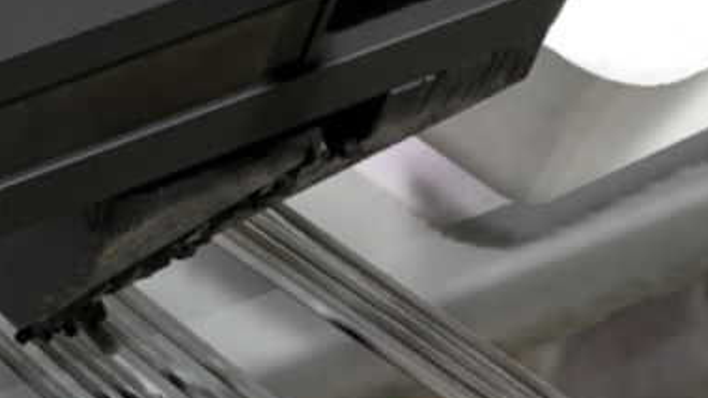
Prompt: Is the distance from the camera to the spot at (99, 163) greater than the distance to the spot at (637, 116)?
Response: no

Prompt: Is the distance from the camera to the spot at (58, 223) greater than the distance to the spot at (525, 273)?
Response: no

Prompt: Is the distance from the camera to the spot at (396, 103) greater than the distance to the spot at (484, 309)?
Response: no

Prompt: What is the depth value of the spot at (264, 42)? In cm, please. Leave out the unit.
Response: 27.2

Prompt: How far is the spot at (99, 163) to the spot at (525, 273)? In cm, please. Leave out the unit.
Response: 33.3

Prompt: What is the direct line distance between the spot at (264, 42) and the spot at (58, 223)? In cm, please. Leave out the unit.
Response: 3.9

